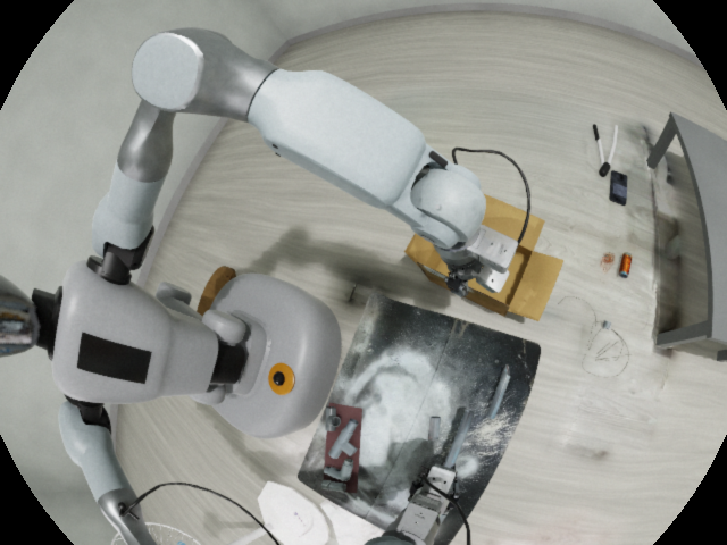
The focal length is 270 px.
Query: Compute the depth difference, the grey pipe tee fitting near (x=353, y=424) minus the long grey pipe near (x=459, y=441). I need it in centimetres. Digits only.
Result: 13
Query: Work out which of pixel (x=175, y=388) and the black phone near (x=618, y=190) is closer to the camera.
Result: pixel (x=175, y=388)
Query: Compare pixel (x=523, y=212) with pixel (x=292, y=91): which one is closer to the camera?
Result: pixel (x=292, y=91)
